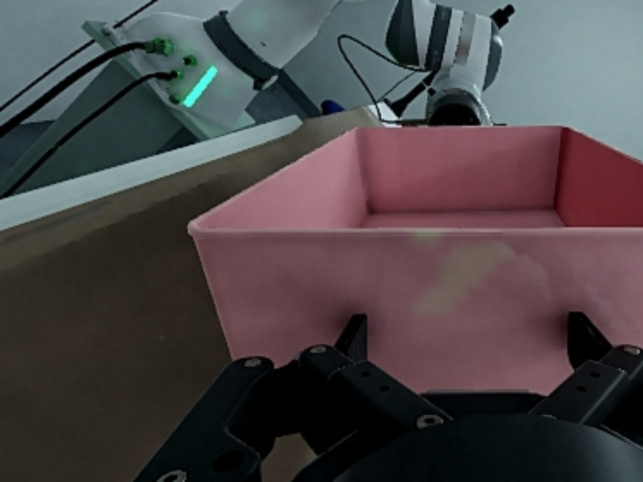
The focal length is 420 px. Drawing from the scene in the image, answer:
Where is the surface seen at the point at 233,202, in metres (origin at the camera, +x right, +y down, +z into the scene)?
(-0.037, -0.022, 0.229)

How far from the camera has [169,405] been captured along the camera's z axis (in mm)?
284

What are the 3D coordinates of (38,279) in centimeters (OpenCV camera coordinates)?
(-13.7, 1.5, 28.1)

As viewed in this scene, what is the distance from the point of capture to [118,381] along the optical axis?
0.902 ft

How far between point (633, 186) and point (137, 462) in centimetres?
32.2

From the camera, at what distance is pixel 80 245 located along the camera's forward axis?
1.014ft

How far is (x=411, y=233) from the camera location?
0.163 metres

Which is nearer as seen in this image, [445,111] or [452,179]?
[452,179]

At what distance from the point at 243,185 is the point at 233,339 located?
277 millimetres

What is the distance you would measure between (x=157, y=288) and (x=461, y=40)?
499mm

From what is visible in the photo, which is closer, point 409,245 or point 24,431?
point 409,245

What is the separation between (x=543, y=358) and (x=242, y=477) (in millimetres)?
135

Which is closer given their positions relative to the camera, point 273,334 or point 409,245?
point 409,245

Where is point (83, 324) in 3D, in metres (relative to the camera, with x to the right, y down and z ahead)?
(-0.116, 0.039, 0.282)

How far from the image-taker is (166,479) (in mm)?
101

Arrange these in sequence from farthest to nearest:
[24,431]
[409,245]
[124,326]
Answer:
[124,326] > [24,431] > [409,245]

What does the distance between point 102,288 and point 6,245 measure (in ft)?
0.160

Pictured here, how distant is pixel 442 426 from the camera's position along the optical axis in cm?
6.3

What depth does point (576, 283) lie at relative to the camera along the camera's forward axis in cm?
15.4

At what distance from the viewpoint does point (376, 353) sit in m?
0.197

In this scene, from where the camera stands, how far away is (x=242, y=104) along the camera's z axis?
0.752 m

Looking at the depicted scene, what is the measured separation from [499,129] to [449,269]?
0.319m

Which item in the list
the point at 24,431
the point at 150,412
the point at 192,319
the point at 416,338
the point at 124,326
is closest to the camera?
the point at 416,338
